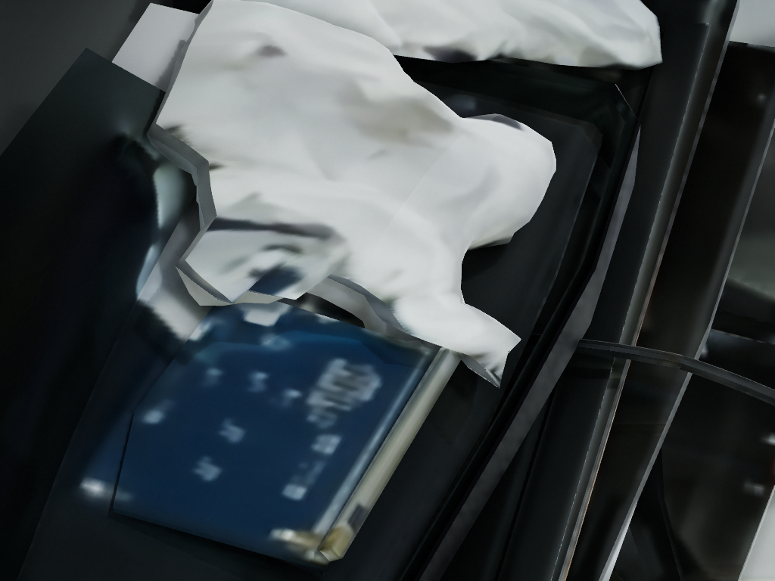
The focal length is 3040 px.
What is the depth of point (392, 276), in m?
0.71
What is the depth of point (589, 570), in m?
0.73
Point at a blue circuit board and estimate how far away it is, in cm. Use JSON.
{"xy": [251, 417], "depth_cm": 70.5}
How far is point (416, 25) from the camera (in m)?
0.78
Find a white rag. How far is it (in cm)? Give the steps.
Location: (312, 139)
Opposite edges: (148, 130), (515, 231)
Size in the image = √((515 − 148)² + (231 − 130)²) = 381 px
Actual size ≈ 9.3 cm
Distance from the camera = focal length × actual size / size in the image = 3040 × 9.3 / 381 = 74.2 cm
